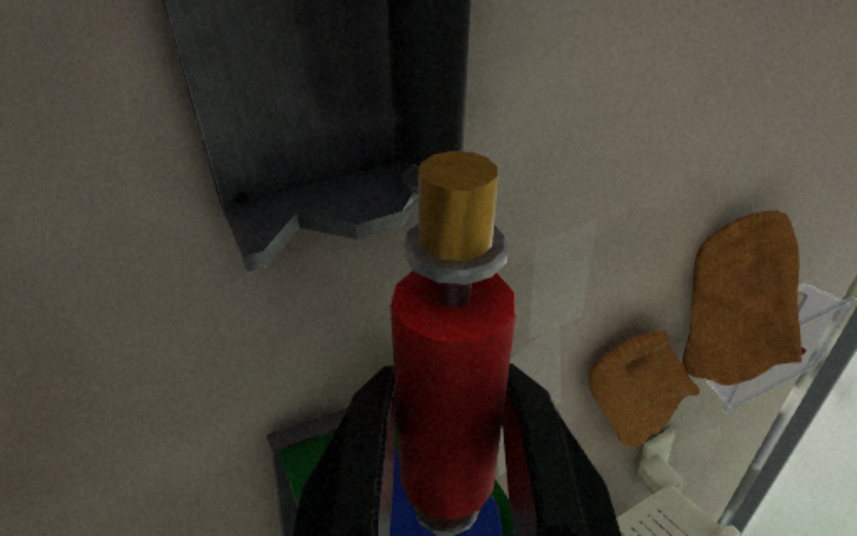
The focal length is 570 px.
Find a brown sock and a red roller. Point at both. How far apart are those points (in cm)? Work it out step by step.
Brown sock: at (749, 278), depth ~ 41.9 cm
Red roller: at (447, 402), depth ~ 12.1 cm
Offset across the image ~ 23.3 cm
Depth offset = 41.9 - 12.1 = 29.8 cm
Distance = sqrt(offset across the image**2 + depth offset**2) = sqrt(23.3**2 + 29.8**2) = 37.8 cm
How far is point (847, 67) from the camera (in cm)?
36.9
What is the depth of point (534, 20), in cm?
24.3
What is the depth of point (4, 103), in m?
0.173
